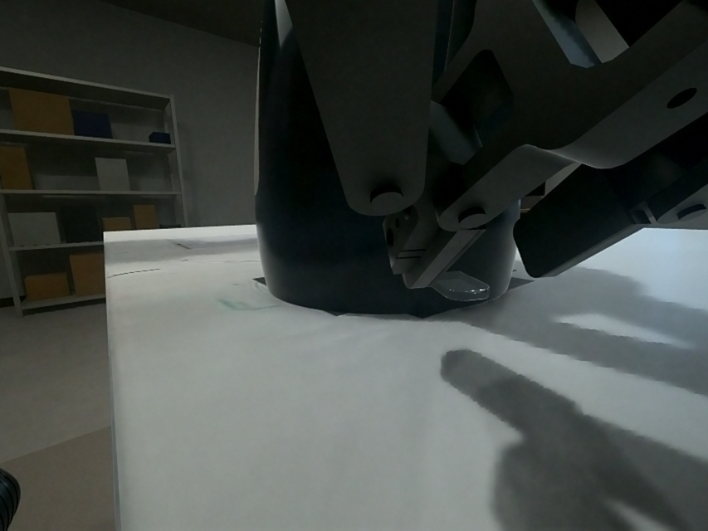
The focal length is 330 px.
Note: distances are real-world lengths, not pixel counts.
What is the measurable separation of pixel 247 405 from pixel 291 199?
93 mm

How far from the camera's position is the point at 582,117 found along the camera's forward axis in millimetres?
36

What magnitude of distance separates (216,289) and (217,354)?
0.320 ft

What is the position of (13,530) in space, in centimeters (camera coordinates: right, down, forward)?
(-86.8, 67.9, 88.6)

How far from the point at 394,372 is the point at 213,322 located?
0.287 ft

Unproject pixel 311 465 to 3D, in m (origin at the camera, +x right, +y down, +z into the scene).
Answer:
(-0.008, 0.038, 0.063)

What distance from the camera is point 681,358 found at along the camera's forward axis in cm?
9.6

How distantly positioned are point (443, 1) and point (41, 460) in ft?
5.36

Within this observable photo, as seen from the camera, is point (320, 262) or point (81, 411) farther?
point (81, 411)

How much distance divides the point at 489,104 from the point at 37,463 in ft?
5.35

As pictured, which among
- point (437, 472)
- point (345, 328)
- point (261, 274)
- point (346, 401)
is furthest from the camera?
point (261, 274)

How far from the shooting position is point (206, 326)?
0.14 metres

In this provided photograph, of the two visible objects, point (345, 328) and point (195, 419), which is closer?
point (195, 419)

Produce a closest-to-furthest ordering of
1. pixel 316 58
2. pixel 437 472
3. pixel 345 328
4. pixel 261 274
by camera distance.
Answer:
pixel 316 58
pixel 437 472
pixel 345 328
pixel 261 274

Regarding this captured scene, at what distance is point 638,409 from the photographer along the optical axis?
0.07 metres

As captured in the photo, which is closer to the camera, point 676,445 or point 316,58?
point 316,58

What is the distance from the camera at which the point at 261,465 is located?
0.06 metres

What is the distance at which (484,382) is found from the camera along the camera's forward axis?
8.8 cm

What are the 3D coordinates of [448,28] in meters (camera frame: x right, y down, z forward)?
(0.039, -0.097, 0.132)

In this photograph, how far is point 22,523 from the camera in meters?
0.91

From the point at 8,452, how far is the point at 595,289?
175.4 cm

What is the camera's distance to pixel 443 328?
5.05 inches

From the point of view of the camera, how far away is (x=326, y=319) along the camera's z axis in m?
0.14
